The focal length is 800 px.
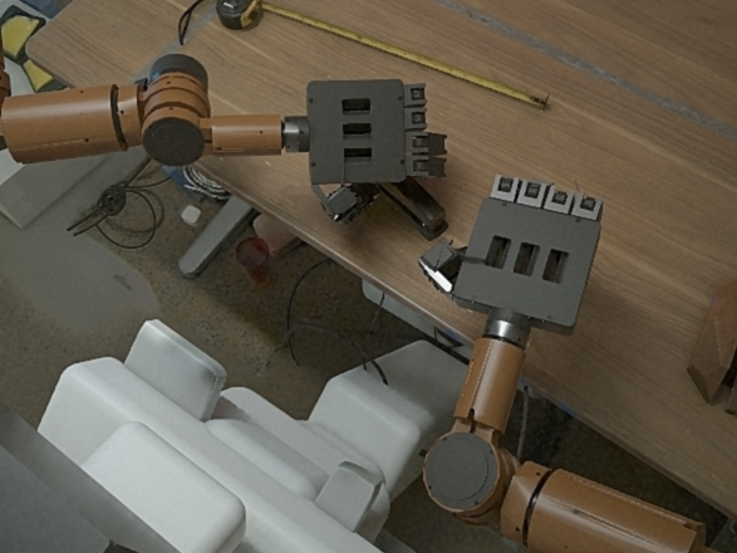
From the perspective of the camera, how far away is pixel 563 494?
74.5cm

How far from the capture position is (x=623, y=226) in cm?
108.8

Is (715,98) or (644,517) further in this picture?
(715,98)

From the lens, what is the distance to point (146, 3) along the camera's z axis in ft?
4.310

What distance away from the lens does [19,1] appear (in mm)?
2264

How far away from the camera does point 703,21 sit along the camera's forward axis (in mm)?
1233

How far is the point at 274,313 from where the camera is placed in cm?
200.6

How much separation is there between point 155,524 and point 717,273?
75.6 centimetres

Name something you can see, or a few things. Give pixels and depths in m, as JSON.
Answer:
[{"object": "red tumbler", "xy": [254, 258], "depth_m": 2.011}, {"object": "tape measure", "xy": [229, 9], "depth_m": 1.252}]

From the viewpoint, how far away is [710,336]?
3.190ft

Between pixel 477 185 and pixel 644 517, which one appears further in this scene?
pixel 477 185

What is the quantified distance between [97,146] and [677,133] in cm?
79.7

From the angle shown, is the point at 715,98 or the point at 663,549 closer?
the point at 663,549

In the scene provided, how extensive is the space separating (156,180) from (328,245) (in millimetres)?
1243

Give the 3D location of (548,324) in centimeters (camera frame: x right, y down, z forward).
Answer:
(18.0, 4.8, 80.8)

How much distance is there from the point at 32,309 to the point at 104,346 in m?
0.234

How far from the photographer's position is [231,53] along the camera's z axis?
4.121 feet

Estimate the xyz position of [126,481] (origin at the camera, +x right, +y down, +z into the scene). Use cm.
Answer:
(-24.3, 20.6, 80.2)
